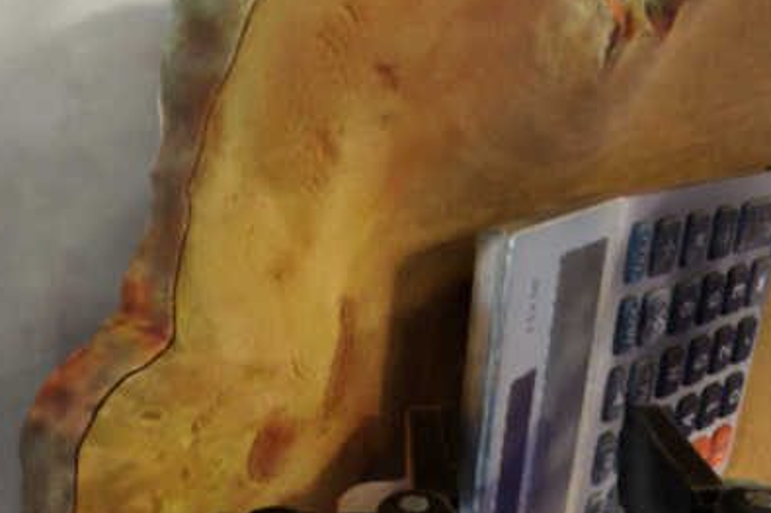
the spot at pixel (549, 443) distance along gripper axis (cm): 1.3
